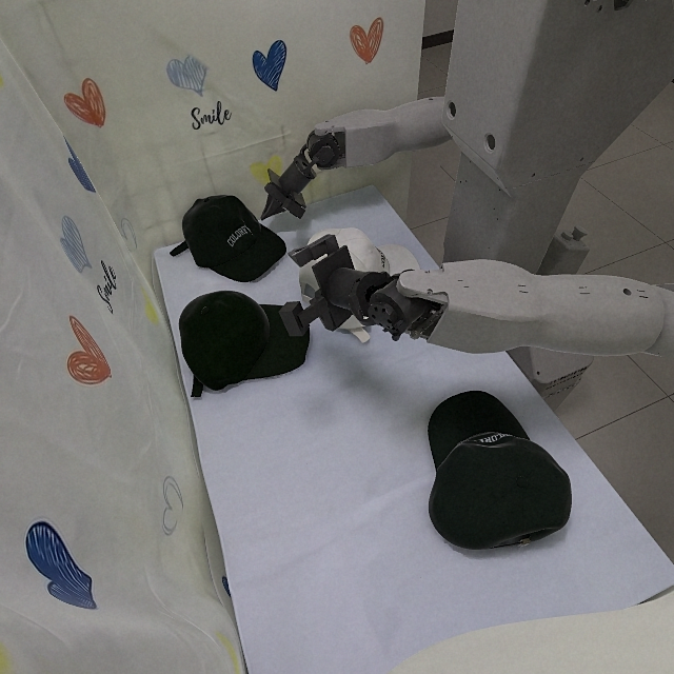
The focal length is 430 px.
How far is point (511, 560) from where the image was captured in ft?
2.049

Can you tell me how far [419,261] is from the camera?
984mm

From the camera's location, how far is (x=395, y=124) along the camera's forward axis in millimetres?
932

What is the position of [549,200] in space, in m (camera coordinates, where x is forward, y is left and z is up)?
(0.831, -0.412, 0.265)

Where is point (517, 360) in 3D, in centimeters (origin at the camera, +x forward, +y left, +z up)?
(127.0, -53.6, -7.0)

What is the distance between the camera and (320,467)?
2.368ft

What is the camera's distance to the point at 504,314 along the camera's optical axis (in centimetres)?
49.3

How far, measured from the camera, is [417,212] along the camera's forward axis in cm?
221.1

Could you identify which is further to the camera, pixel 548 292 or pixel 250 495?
pixel 250 495

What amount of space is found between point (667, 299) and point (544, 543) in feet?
1.252

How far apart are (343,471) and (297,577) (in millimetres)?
170

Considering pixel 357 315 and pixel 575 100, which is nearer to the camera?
pixel 357 315

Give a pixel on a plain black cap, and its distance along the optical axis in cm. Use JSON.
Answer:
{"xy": [224, 351], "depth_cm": 76.8}

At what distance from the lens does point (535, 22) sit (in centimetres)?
54.6

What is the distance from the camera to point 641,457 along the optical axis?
142.4cm

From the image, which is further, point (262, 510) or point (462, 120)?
point (462, 120)

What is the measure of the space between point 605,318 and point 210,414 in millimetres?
643

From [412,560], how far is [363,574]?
0.243ft
